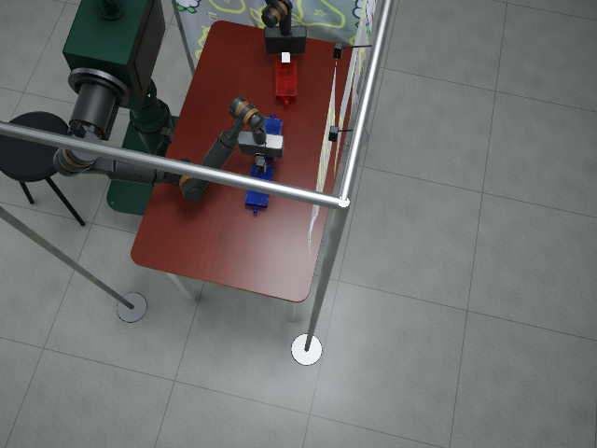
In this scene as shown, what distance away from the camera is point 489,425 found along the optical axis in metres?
2.32

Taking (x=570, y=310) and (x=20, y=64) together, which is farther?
(x=20, y=64)

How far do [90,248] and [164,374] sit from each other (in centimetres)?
69.4

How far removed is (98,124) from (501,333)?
1913mm

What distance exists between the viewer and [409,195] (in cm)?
267.2

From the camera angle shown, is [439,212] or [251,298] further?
[439,212]

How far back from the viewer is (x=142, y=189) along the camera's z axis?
7.833 feet

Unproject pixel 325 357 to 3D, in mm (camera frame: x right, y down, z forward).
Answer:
(117, 586, 2402)

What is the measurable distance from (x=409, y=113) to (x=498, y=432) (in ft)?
5.16

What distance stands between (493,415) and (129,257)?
1770 mm

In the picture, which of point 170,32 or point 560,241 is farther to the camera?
point 170,32

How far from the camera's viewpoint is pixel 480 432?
230.7 cm

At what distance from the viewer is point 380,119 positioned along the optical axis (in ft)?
9.24

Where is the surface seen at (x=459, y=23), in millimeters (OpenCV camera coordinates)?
(895, -1113, 3030)

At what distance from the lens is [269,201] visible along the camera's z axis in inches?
72.88

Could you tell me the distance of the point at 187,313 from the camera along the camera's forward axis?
2458 millimetres

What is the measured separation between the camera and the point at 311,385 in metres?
2.36
